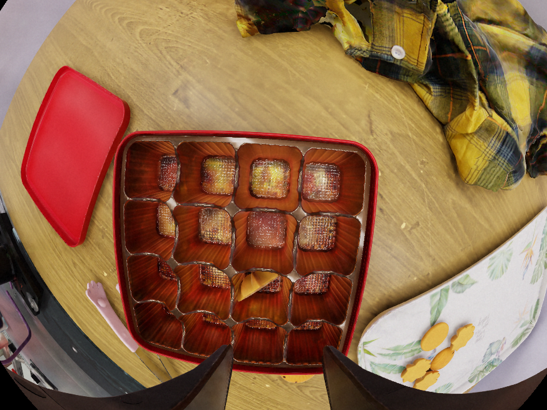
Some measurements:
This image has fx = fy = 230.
Q1. How far ahead of your fingertips is the brown compartment container at (176, 307), counting only the way the gripper faces?
A: 0.04 m
B: 0.06 m
C: 0.02 m
D: 0.03 m
A1. A

Q2. How far would my fingertips travel in a straight line to get to the red square box lid at (71, 146)?
A: 0.07 m
B: 0.30 m
C: 0.19 m
D: 0.12 m
A2. B

Q3. how much further forward from the fingertips to the point at (420, 368)
A: 0.09 m
B: 0.05 m
C: 0.03 m
D: 0.01 m
A3. C

Q4. Left or right of the gripper: the brown compartment container at (176, 307)?
A: left
B: right
A4. A

Q5. Operator question: how far should I jog the arm left/right and up/down to center on the point at (171, 39)?
A: right 0.12 m, up 0.19 m
B: left 0.12 m, down 0.19 m
C: right 0.12 m, down 0.19 m
D: left 0.12 m, up 0.19 m
A5. D

Q6. Which direction, left or right, aligns the end effector with the point at (337, 332)?
A: right
B: left
A6. A

Q7. To point the jaws dead-on at the point at (420, 368), how much should they move horizontally and vertically in the end effector's frame?
A: right 0.18 m, up 0.17 m
B: left 0.18 m, down 0.17 m
C: right 0.18 m, down 0.17 m
D: left 0.18 m, up 0.17 m
A7. C

